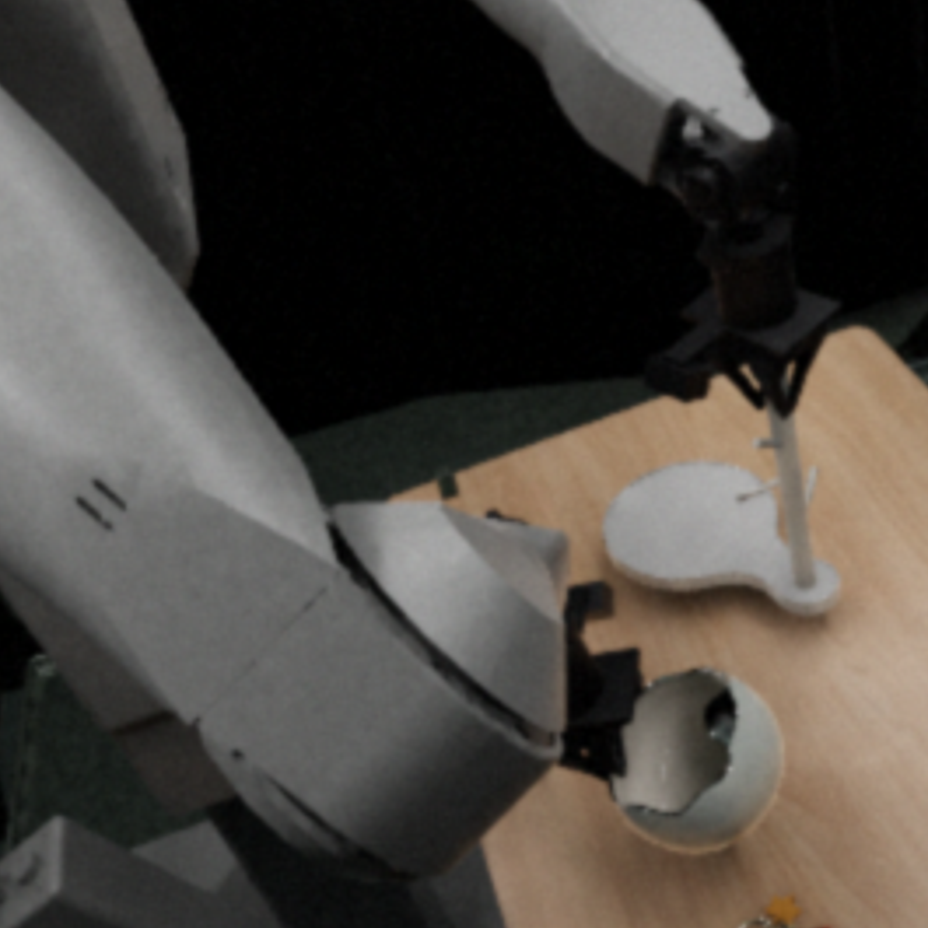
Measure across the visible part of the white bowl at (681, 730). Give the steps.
Real size ≈ 13.3 cm
Opposite edges: (670, 846), (728, 672)
Size in the image = sqrt((728 - 670)^2 + (846 - 672)^2) = 183 px
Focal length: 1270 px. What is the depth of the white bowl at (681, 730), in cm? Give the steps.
Distance from the camera = focal length * real size / size in the image = 1270 * 13.3 / 183 = 92.3 cm
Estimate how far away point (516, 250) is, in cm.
241.1
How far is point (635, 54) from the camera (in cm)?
84.9
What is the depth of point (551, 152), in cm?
230.3
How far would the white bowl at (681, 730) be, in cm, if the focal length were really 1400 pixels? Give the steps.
Distance from the camera = focal length * real size / size in the image = 1400 * 13.3 / 183 = 101.7 cm
